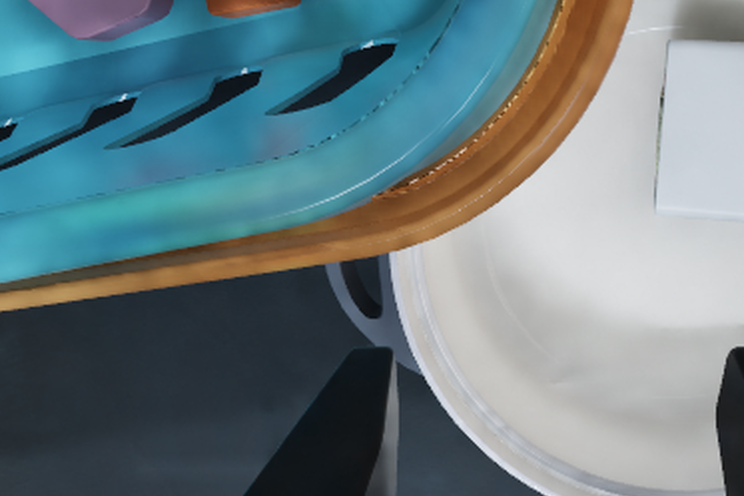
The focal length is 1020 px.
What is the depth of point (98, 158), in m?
0.179
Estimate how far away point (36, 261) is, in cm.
14.3
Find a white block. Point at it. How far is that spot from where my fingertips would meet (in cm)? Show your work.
Where the fingertips would meet: pixel (558, 384), depth ≈ 10.1 cm
White block: pixel (705, 144), depth ≈ 20.8 cm
Forward = object depth - fingertip depth = 20.8 - 10.1 = 10.7 cm
Right of the fingertips ≈ 4.0 cm
Down from the fingertips ≈ -3.6 cm
Distance = √(forward² + right² + down²) = √(10.7² + 4.0² + (-3.6)²) = 12.0 cm
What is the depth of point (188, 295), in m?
0.276
